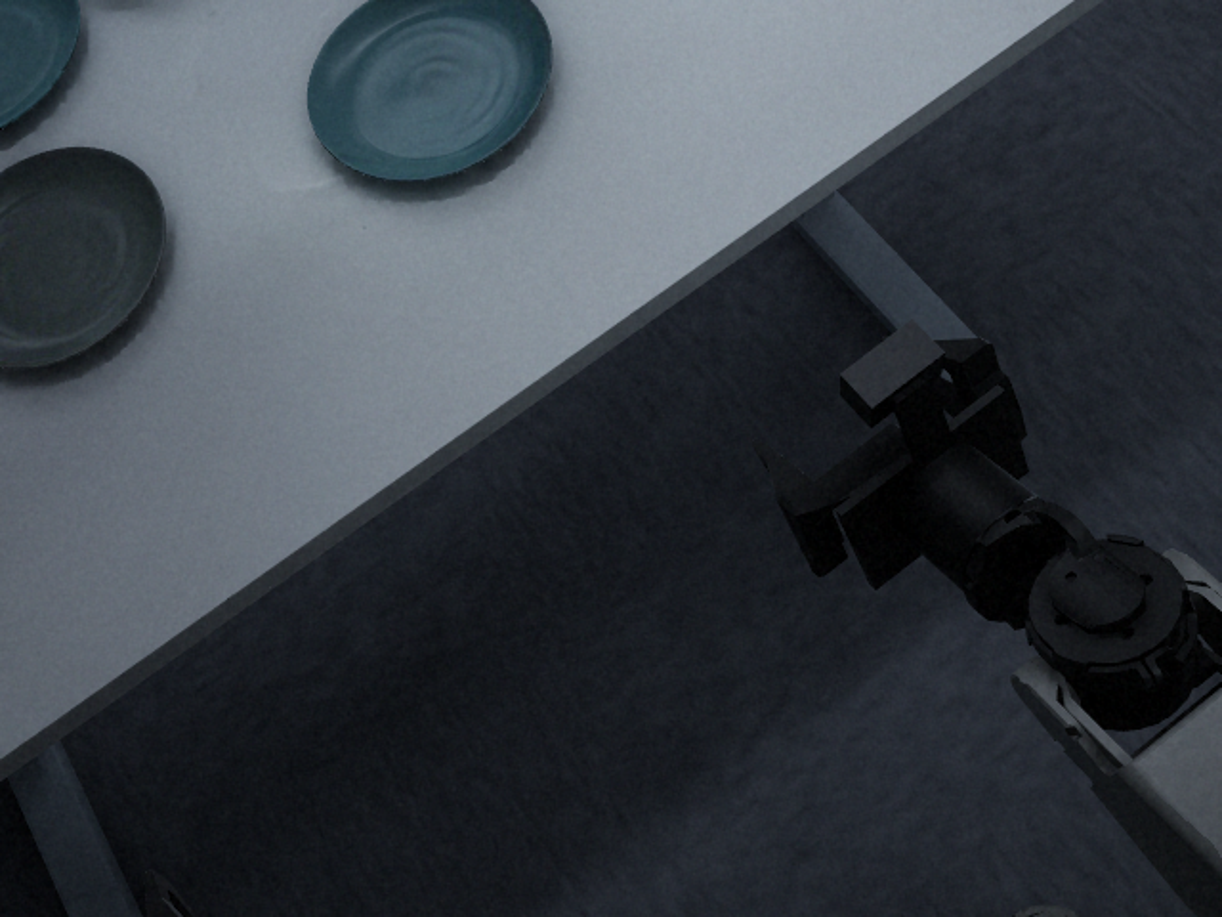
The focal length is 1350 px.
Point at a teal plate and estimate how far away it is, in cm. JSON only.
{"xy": [436, 62], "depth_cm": 100.0}
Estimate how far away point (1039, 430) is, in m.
1.601
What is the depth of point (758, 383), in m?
1.692
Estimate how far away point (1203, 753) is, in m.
0.532
